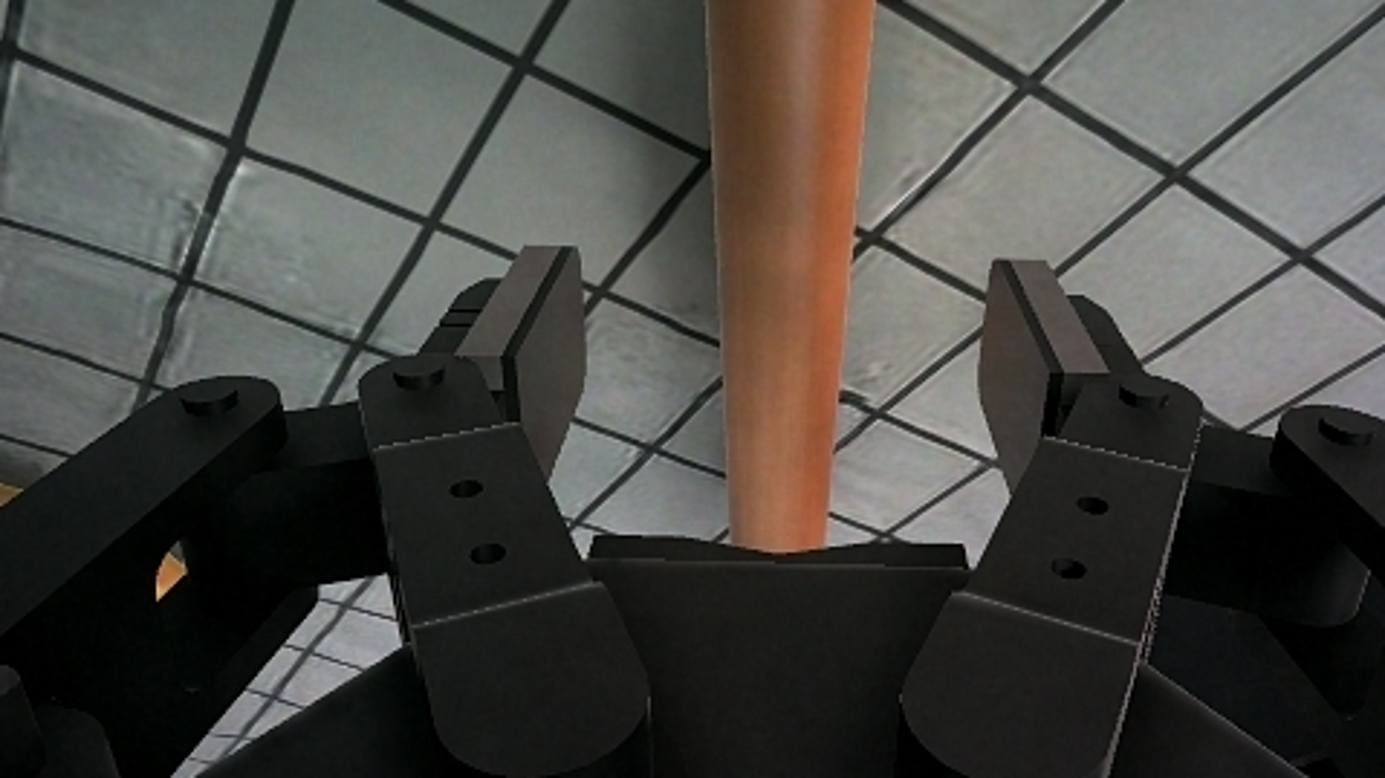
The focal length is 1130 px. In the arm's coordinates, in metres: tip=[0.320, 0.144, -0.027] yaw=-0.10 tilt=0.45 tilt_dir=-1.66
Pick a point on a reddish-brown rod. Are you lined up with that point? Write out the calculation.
Reddish-brown rod: at (776, 41)
Where the gripper would land: (787, 149)
Error right in the picture ≈ -0.002 m
Error up in the picture ≈ 0.020 m
Picture right, in the arm's axes = (cos(yaw), sin(yaw)) = (cos(-0.10), sin(-0.10)) = (0.995, -0.100)
Picture up, in the arm's axes = (-sin(yaw), cos(yaw)) = (0.100, 0.995)
Move = error right * picture right + error up * picture up = -0.002 * (0.995, -0.100) + 0.020 * (0.100, 0.995) = (0.000, 0.020) m
Target = tip + move = (0.320, 0.144) + (0.000, 0.020) = (0.320, 0.164) m
Distance to move = sqrt(0.000^2 + 0.020^2) = 0.02000 m
Lined up (within 0.02 m)? 0.02000 >= 0.02, so no
